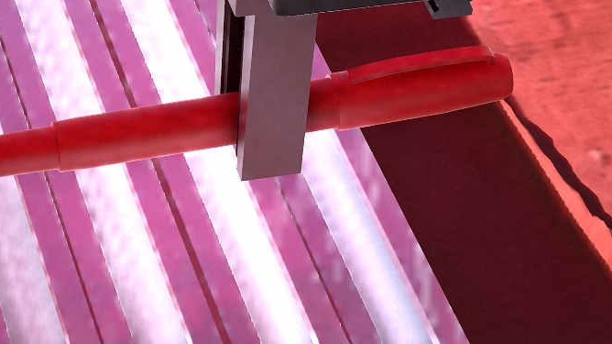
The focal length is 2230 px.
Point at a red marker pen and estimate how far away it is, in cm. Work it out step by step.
Location: (180, 132)
Opposite edges: (103, 112), (111, 165)
Span in the image = √((111 − 103)² + (165 − 112)²) = 54 px
Physical span ≈ 1.1 cm
Depth = focal length × physical span ÷ span in the image = 2230 × 1.1 ÷ 54 = 45.4 cm
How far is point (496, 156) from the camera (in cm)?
61.3
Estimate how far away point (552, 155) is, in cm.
61.5
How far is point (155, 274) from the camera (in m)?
0.514
